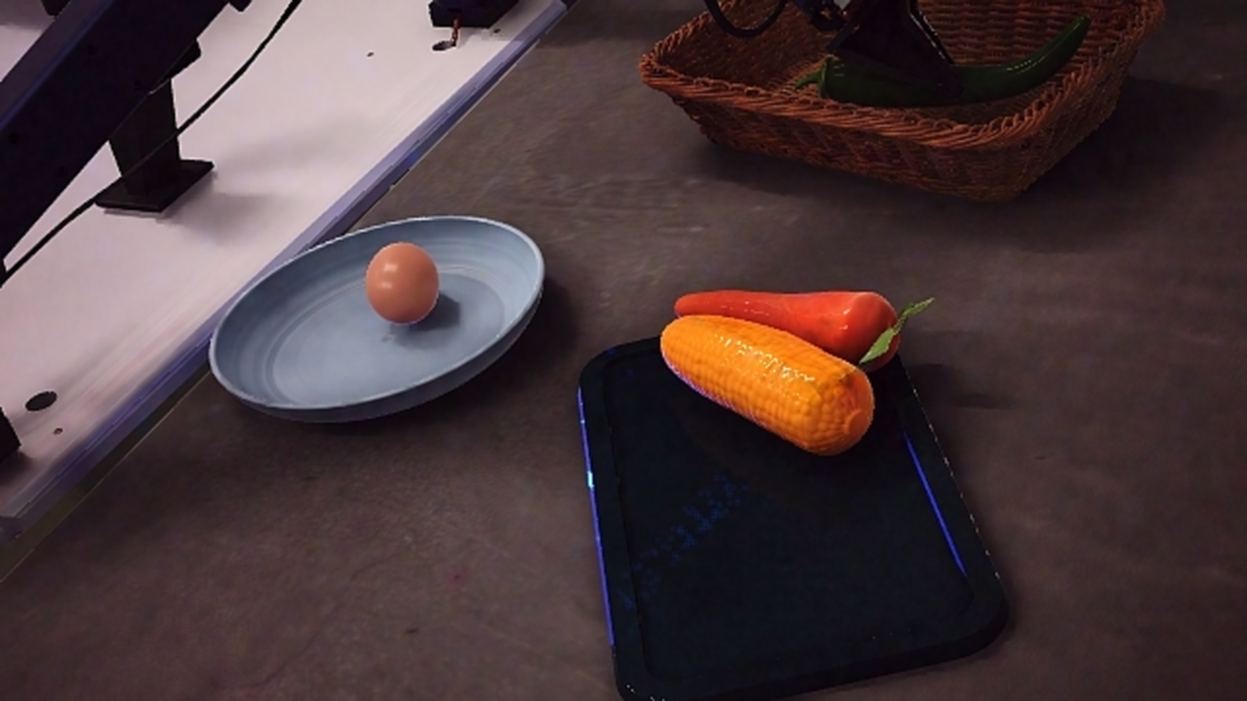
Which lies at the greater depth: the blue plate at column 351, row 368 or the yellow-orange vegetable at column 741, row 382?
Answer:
the blue plate
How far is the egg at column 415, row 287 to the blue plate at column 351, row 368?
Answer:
around 0.059 m
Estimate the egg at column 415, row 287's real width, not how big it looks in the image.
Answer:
around 0.042 m
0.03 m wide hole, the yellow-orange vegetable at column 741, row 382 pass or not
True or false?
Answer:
false
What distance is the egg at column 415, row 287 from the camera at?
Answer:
around 0.915 m
